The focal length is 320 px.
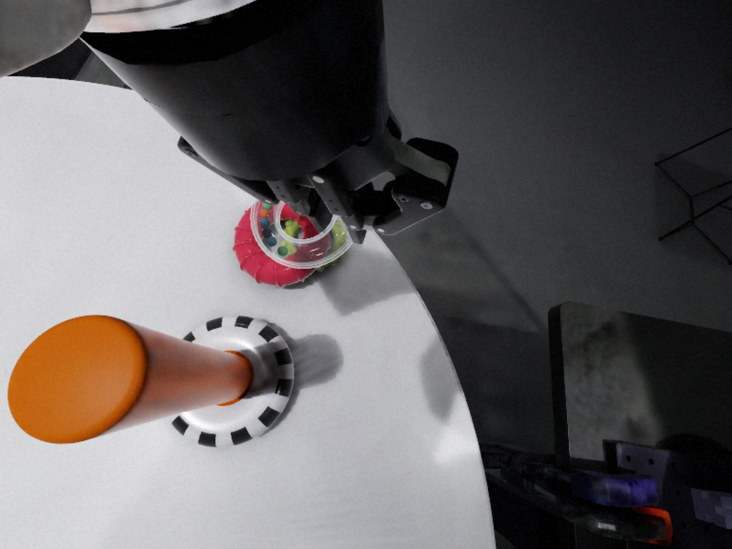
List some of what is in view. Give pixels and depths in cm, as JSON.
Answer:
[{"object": "orange post", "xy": [50, 402], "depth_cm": 9.9}]

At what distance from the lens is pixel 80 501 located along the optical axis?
0.24m

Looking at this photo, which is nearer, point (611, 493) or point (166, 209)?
point (611, 493)

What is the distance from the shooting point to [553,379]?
14.49 inches

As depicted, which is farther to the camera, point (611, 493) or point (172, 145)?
point (172, 145)

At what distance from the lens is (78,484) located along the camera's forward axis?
0.25 metres

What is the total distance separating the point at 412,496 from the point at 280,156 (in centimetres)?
29.4

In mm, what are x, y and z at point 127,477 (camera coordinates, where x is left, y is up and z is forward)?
(190, -161, 253)

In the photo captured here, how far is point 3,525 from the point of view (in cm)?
23.5

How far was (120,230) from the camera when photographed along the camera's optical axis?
1.035 feet

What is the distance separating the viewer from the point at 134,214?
32.2 cm

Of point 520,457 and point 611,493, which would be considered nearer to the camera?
point 611,493

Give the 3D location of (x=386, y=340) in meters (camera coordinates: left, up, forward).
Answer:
(-0.020, -0.065, 0.313)

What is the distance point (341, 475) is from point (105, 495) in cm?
18.3

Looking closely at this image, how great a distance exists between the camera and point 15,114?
0.34 m

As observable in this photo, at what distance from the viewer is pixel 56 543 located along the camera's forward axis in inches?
9.27

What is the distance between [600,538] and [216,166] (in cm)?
44.5

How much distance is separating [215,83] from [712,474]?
1.732ft
